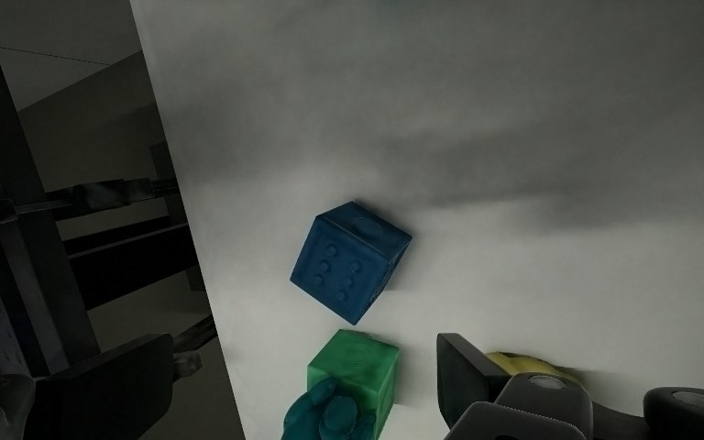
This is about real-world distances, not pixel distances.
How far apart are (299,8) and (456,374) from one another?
0.26 m

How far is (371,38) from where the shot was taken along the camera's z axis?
22.6cm

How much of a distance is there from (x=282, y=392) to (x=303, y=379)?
36 mm

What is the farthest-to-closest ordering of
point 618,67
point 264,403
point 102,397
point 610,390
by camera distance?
1. point 264,403
2. point 610,390
3. point 618,67
4. point 102,397

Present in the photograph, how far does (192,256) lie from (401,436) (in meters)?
0.44

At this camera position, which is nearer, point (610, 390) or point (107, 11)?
point (610, 390)

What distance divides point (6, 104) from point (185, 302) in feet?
4.83

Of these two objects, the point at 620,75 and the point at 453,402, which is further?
the point at 620,75

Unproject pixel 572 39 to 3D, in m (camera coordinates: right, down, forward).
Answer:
(0.118, -0.096, 0.182)

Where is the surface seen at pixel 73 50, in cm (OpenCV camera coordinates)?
(-101.3, -61.6, 123.9)

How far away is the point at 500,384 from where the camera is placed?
62 mm

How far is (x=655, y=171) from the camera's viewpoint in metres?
0.18

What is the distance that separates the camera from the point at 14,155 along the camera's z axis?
10.88 inches

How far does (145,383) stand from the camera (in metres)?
0.09

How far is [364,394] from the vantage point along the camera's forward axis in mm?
229

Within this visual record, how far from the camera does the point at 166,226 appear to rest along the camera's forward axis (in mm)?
1178

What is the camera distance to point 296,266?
22.7 cm

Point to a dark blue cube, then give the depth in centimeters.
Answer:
(369, 257), 20.2 centimeters
